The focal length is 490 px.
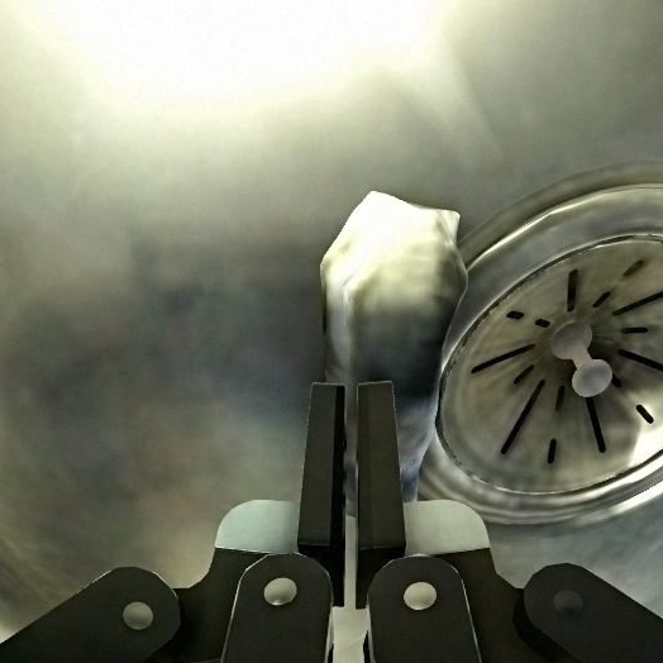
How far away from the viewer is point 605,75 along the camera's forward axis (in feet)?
0.220

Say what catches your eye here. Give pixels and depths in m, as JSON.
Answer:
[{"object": "sink drain strainer", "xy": [623, 337], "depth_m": 0.127}]

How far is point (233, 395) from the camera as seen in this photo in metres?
0.112

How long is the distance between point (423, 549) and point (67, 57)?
100mm

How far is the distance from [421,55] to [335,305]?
49mm

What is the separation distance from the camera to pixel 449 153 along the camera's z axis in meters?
0.078

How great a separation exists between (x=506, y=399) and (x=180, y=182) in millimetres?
104

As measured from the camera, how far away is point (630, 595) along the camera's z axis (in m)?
0.178

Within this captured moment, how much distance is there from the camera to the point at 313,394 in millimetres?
89

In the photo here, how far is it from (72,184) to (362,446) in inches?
2.84

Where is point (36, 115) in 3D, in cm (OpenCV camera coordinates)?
(-5.7, -3.9, 7.5)

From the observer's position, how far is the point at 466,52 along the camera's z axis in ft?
0.221

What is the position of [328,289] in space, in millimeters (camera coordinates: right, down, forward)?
(-1, -8, 94)

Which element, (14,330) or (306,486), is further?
(14,330)

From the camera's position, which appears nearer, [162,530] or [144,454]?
[144,454]

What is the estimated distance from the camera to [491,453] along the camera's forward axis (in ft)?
0.446

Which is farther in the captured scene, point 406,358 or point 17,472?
point 17,472

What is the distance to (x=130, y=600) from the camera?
0.053 meters
